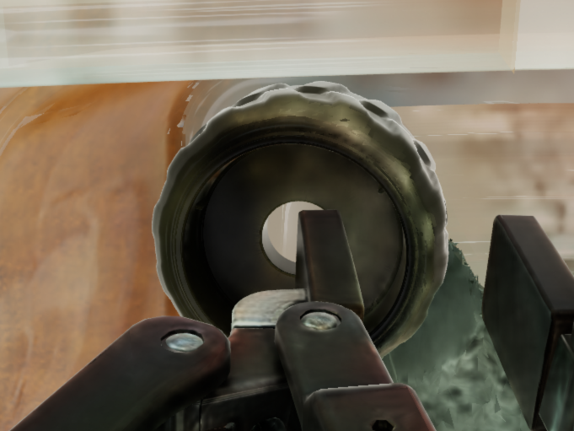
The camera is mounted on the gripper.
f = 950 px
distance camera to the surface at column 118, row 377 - 4 in.
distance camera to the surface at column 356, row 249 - 7 in.
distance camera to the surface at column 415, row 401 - 4 in.
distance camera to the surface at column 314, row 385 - 4 in.
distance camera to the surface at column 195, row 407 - 5 in.
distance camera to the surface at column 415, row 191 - 7 in.
